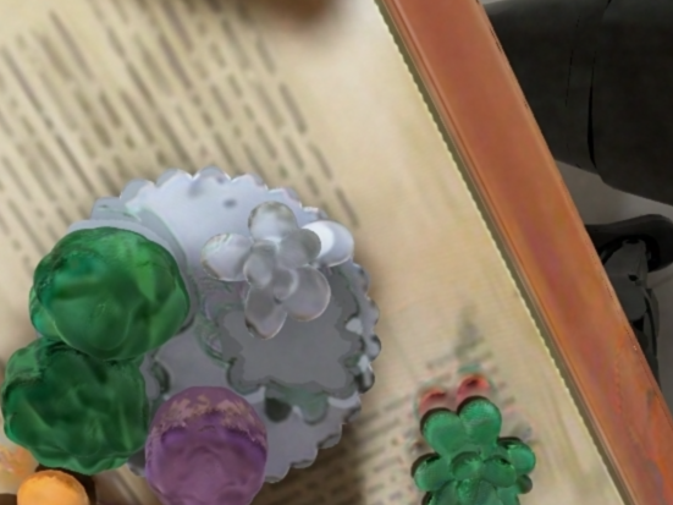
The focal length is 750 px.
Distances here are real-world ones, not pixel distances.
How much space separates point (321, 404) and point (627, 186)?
19.8 cm

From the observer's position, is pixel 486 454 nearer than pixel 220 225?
No

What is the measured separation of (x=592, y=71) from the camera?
0.295 metres

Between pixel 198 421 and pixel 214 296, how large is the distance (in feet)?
0.080

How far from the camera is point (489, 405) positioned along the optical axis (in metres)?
0.170

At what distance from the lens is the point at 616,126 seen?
0.290 m

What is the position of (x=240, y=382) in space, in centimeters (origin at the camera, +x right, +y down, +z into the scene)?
(-2.0, 2.6, 15.2)

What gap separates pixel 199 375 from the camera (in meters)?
0.151

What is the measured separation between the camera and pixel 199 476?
14.2 centimetres

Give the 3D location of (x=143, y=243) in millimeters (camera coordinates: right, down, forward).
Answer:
(-36, -2, 141)

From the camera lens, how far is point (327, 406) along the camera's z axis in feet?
0.504

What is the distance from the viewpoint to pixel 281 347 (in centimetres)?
15.0

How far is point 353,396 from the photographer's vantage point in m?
0.153

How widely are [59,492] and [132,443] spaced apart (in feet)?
0.127

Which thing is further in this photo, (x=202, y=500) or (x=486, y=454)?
(x=486, y=454)

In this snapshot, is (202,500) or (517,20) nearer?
(202,500)

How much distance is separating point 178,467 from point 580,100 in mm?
230
